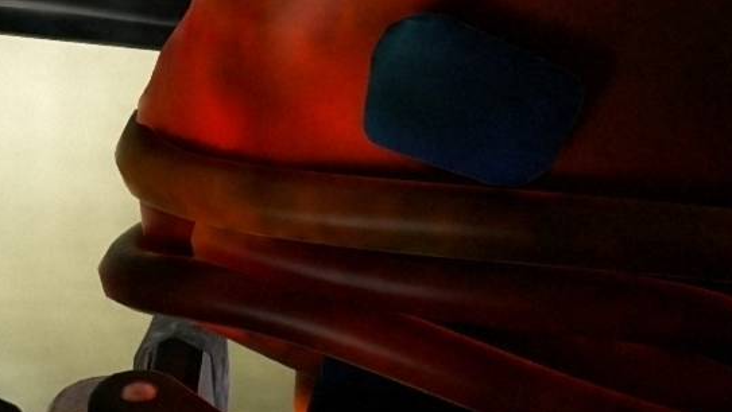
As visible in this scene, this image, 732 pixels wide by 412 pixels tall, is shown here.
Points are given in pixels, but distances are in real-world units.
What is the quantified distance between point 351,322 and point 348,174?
0.59 inches

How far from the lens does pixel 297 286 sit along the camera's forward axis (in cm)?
8.6

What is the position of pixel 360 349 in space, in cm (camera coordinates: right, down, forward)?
(-0.1, 1.4, 9.0)

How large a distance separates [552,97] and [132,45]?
0.07m

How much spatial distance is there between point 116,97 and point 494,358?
158 mm

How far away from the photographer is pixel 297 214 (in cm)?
8.1

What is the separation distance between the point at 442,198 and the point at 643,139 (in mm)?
19

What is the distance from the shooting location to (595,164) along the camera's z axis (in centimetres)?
8.4

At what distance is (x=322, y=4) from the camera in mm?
77

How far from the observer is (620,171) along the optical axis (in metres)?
0.09

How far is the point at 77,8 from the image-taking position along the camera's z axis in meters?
0.12

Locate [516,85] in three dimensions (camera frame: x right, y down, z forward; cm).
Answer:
(1.2, -0.9, 7.1)

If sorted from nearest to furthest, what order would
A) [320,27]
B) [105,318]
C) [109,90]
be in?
[320,27]
[109,90]
[105,318]

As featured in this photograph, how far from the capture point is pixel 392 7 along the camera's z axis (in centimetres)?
7.6

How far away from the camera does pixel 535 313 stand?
0.08 meters

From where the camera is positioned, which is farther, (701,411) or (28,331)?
(28,331)

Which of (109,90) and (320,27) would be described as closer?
(320,27)

